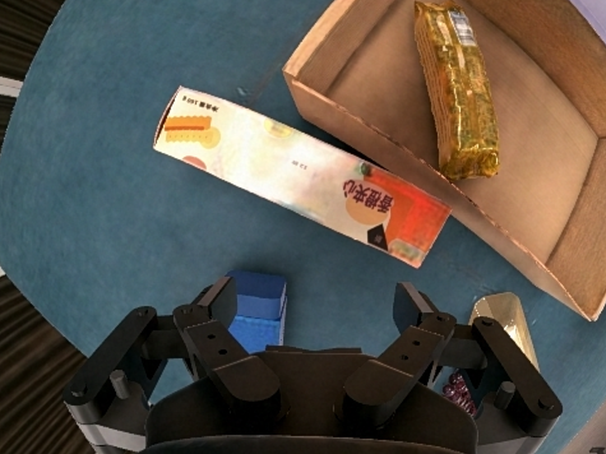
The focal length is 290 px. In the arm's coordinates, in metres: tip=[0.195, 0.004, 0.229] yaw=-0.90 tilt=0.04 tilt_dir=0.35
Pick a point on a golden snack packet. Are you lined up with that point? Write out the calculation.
Golden snack packet: pixel (458, 77)
Spot straight below the gripper: (315, 241)
Error right in the picture ≈ 0.118 m
Error up in the picture ≈ 0.162 m
Picture right, in the arm's axes = (cos(yaw), sin(yaw)) = (cos(-0.90), sin(-0.90)) = (0.622, -0.783)
Picture up, in the arm's axes = (-sin(yaw), cos(yaw)) = (0.783, 0.622)
Move = error right · picture right + error up · picture up = 0.118 · (0.622, -0.783) + 0.162 · (0.783, 0.622) = (0.200, 0.008) m
Goal = tip + move = (0.195, 0.004) + (0.200, 0.008) = (0.395, 0.012) m
Distance to move = √(0.200² + 0.008²) = 0.200 m
Lined up (within 0.02 m)? 0.200 ≥ 0.02, so no
